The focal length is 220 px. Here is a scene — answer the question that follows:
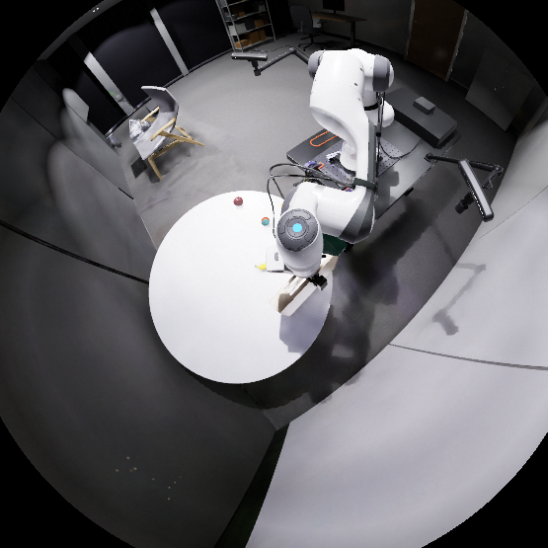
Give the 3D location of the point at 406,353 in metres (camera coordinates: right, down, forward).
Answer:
(0.767, 0.476, 1.057)

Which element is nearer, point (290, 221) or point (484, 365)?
point (290, 221)

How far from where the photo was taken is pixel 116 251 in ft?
4.24

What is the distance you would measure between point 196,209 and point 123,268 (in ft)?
2.25

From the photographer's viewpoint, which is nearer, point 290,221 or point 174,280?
point 290,221

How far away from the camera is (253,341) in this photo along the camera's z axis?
952 mm

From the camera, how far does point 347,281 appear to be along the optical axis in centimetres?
165.5

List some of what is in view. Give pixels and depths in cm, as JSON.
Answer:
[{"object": "wooden tray", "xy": [279, 302], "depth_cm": 68.8}]

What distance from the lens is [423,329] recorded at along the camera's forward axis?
1.13 m

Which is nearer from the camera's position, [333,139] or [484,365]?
[484,365]

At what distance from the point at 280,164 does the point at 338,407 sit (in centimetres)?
133.1

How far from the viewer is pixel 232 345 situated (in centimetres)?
96.4

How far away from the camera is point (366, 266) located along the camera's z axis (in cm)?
165.0

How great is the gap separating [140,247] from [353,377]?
2098mm

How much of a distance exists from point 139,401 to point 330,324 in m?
1.36

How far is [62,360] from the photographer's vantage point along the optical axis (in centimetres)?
46.9

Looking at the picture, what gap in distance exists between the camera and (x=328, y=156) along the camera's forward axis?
0.98m

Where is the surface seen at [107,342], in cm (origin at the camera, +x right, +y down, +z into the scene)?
(-74.7, 31.3, 74.9)
